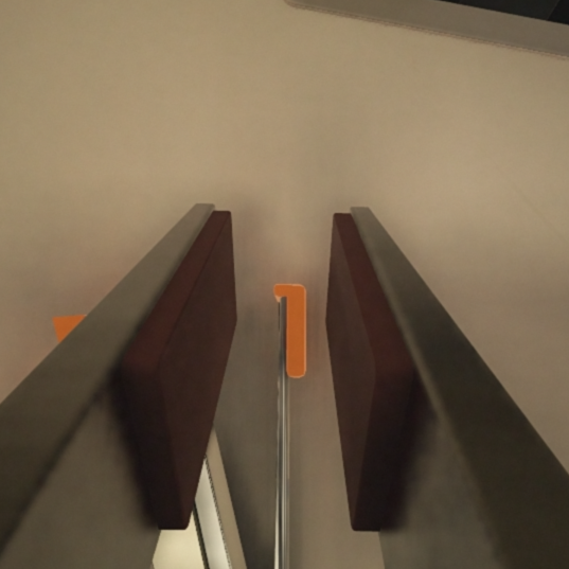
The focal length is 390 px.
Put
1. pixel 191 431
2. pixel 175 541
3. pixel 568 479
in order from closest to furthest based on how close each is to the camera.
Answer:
1. pixel 568 479
2. pixel 191 431
3. pixel 175 541

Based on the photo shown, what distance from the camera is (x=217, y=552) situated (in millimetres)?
75

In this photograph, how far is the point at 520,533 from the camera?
0.063 feet

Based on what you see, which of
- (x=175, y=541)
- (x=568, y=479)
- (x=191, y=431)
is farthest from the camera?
(x=175, y=541)

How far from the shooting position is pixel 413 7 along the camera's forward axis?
10.3 cm

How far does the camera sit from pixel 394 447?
0.117 feet

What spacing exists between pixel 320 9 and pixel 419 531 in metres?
0.119

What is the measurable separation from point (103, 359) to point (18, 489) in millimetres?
11

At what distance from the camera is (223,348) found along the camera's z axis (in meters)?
0.062

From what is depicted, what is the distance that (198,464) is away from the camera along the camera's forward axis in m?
0.047

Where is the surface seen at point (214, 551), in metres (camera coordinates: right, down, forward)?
(-0.013, 0.051, 0.075)

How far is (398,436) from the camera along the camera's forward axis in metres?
0.035

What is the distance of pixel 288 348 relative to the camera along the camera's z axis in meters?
0.076

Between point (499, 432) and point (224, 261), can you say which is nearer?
point (499, 432)

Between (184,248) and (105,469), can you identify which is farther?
(184,248)

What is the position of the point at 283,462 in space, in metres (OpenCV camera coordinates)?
(0.000, 0.034, 0.075)

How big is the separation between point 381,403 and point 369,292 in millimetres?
13

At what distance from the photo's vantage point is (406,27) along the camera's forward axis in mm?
104

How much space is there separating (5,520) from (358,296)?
3.3 cm

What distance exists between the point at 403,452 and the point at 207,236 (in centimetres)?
3.8

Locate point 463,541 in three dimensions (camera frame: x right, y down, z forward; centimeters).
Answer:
(1.0, 1.5, 2.2)

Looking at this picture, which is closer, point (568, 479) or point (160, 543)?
point (568, 479)
